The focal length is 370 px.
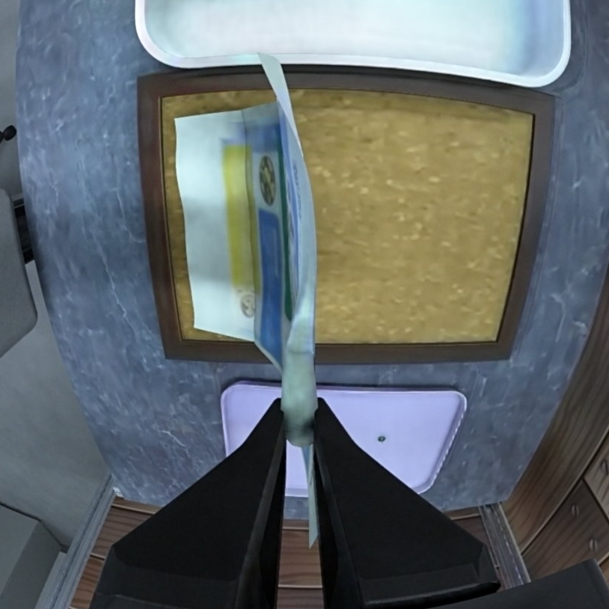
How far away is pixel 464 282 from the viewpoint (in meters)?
0.354

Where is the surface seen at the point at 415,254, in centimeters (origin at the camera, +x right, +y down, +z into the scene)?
(10.7, -4.7, 34.3)

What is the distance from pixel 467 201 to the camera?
1.043 ft

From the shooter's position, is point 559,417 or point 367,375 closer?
point 367,375

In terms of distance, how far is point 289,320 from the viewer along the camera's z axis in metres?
0.272

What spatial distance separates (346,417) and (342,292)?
0.177 meters

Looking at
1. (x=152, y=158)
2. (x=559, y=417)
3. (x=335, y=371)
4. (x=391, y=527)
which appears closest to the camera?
(x=391, y=527)

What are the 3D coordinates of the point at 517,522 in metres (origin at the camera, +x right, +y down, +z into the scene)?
(0.385, 0.404, 0.515)

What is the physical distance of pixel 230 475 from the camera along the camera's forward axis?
6.3 centimetres

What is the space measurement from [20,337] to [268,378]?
29.1cm

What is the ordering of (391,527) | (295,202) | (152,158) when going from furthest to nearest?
1. (152,158)
2. (295,202)
3. (391,527)

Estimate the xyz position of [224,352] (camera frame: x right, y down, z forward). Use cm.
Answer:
(-8.6, 5.2, 38.9)

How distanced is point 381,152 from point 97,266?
32.3 cm

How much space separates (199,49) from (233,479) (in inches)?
13.23

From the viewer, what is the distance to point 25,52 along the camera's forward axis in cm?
25.8

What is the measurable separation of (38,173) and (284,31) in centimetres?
30.4

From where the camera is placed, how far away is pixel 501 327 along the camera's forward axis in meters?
0.371

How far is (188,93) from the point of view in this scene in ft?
0.902

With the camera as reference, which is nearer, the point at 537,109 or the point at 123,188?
the point at 537,109

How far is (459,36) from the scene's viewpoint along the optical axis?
255 mm

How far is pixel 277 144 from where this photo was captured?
0.222 m

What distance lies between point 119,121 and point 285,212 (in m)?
0.218

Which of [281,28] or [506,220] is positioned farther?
[506,220]
